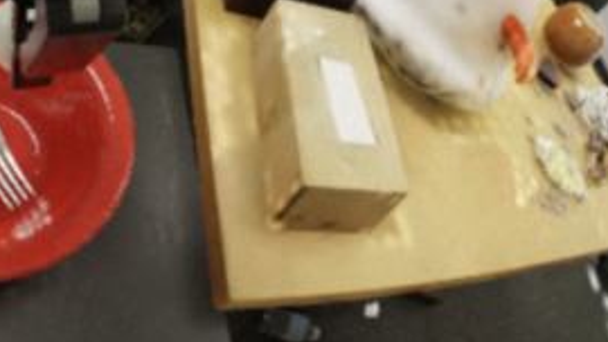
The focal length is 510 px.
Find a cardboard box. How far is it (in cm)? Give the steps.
Pixel: (338, 86)
Edge pixels: (256, 121), (389, 110)
Size in pixels = √((389 - 256)² + (121 - 110)²) = 133 px
Real size ≈ 9.7 cm
Depth = focal length × real size / size in pixels = 510 × 9.7 / 133 = 37.2 cm
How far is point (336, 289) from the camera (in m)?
0.305
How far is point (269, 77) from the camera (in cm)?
36.1
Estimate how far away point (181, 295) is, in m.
0.290
